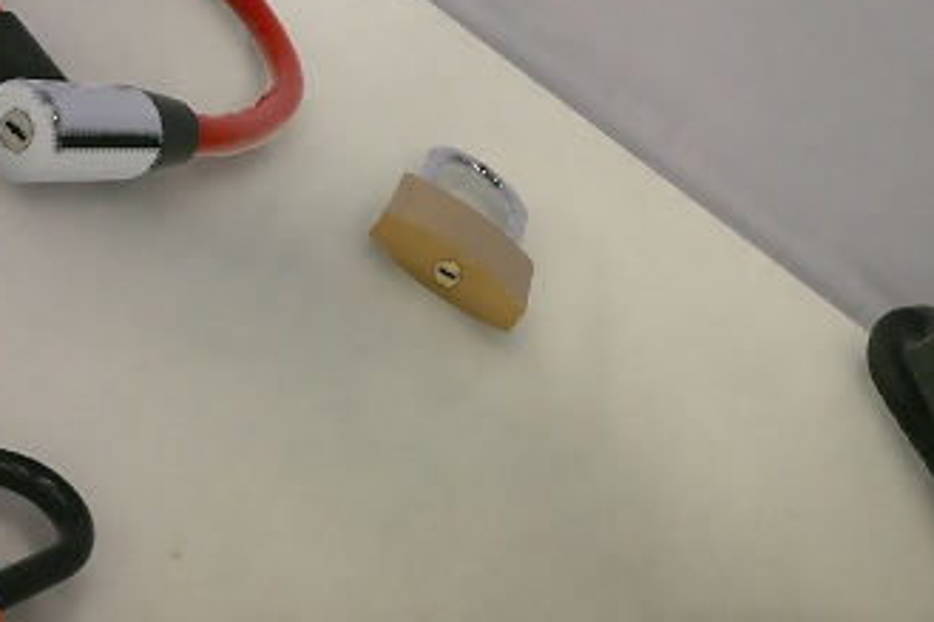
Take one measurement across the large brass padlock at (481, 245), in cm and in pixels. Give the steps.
Physical size ≈ 5.7 cm
Edges: (397, 183), (530, 282)
Apparent size = sqrt((530 - 397)^2 + (282 - 183)^2) = 166 px
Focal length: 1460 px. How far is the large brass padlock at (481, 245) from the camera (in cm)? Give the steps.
Depth = focal length * physical size / apparent size = 1460 * 5.7 / 166 = 50.1 cm
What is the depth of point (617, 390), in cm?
52.1
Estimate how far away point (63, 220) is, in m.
0.368
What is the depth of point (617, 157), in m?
0.790
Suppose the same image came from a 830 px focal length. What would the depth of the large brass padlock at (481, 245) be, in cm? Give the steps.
Depth = focal length * physical size / apparent size = 830 * 5.7 / 166 = 28.5 cm
